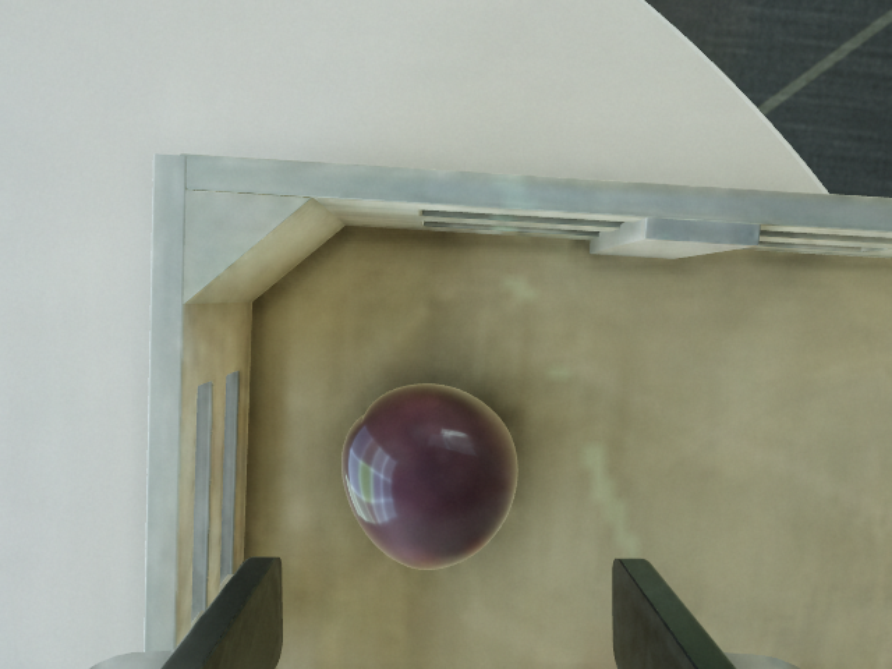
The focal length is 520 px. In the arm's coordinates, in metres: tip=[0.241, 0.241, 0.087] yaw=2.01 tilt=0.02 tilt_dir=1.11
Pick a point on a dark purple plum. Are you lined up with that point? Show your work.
Dark purple plum: pixel (403, 463)
Going straight down, the gripper lands at: (445, 528)
Error right in the picture ≈ -0.011 m
Error up in the picture ≈ 0.016 m
Picture right, in the arm's axes = (cos(yaw), sin(yaw)) = (cos(2.01), sin(2.01)) = (-0.425, 0.905)
Picture up, in the arm's axes = (-sin(yaw), cos(yaw)) = (-0.905, -0.425)
Move = error right * picture right + error up * picture up = -0.011 * (-0.425, 0.905) + 0.016 * (-0.905, -0.425) = (-0.010, -0.017) m
New position = tip + move = (0.241, 0.241) + (-0.010, -0.017) = (0.231, 0.224) m
Length of the move = sqrt((-0.010)^2 + (-0.017)^2) = 0.01972 m
Lined up (within 0.02 m)? 0.01972 < 0.02, so yes
